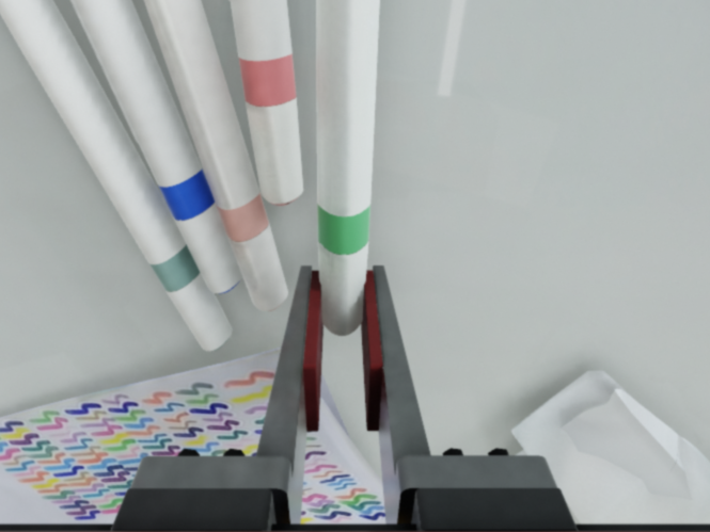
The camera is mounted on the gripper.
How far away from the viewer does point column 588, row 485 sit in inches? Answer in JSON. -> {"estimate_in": 7.6}
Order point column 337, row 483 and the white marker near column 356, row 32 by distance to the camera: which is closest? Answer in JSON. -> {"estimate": "white marker near column 356, row 32"}
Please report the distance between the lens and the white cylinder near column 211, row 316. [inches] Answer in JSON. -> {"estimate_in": 6.6}
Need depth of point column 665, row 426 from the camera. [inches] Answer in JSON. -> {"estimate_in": 7.4}
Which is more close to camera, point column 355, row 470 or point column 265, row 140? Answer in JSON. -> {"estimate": "point column 265, row 140"}
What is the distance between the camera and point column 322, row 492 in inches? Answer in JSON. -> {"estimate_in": 9.4}
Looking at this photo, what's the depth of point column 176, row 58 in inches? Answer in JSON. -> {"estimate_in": 4.6}
